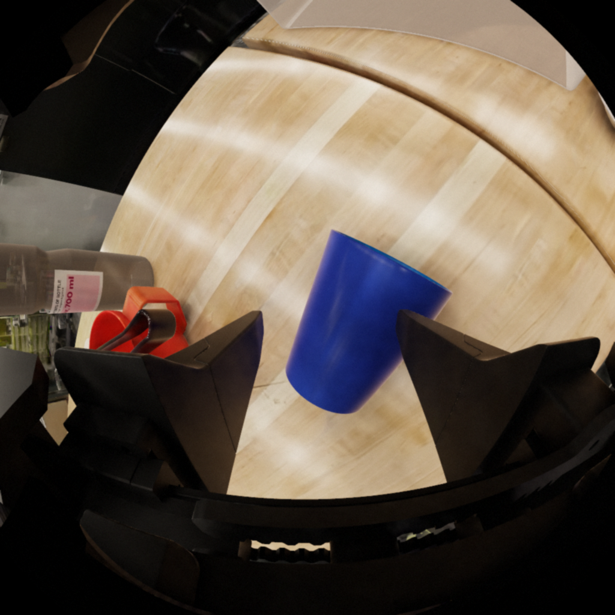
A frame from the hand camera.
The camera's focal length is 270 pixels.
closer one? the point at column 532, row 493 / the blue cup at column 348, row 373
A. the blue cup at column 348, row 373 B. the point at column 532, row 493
B.
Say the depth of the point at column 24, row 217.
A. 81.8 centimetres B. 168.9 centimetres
A.
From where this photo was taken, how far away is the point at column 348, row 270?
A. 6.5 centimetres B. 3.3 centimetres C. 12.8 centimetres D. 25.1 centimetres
C.
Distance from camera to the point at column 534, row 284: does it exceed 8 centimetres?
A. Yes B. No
A.
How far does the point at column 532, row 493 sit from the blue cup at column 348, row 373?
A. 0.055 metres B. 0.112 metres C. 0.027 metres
B.
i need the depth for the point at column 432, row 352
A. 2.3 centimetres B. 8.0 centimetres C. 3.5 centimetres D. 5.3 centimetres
B.
